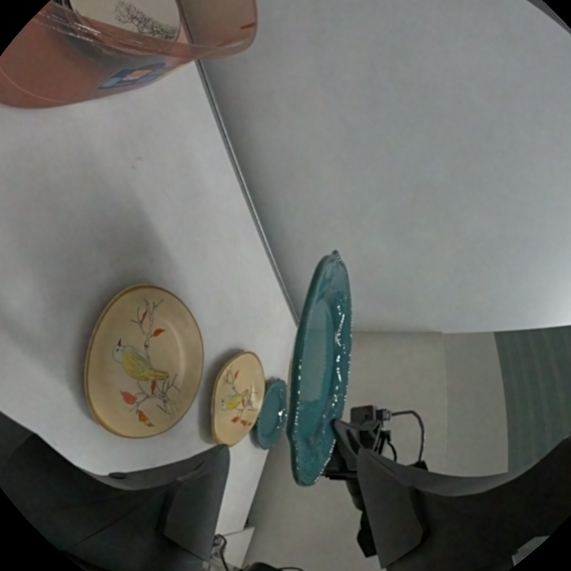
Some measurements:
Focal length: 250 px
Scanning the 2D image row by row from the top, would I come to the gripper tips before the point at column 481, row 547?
Yes.
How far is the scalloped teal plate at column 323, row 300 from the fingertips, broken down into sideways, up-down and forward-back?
0.026 m to the right, 0.022 m up and 0.139 m forward, gripper frame.
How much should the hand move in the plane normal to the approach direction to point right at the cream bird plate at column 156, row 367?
The in-plane displacement from the gripper axis to the cream bird plate at column 156, row 367 amounts to 0.191 m to the left and 0.097 m down.
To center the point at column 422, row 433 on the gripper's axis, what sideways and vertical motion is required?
The sideways and vertical offset from the gripper's axis to the point at column 422, row 433 is 0.210 m to the right and 0.235 m down.
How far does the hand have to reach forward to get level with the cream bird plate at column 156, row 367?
0.173 m forward.
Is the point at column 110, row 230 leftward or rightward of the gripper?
My answer: left.
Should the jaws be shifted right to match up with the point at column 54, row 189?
No.
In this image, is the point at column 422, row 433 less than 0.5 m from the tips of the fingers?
Yes.
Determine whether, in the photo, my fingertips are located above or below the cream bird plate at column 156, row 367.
In the photo, the fingertips are below the cream bird plate at column 156, row 367.
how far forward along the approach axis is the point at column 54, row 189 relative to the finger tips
Looks like 0.108 m.
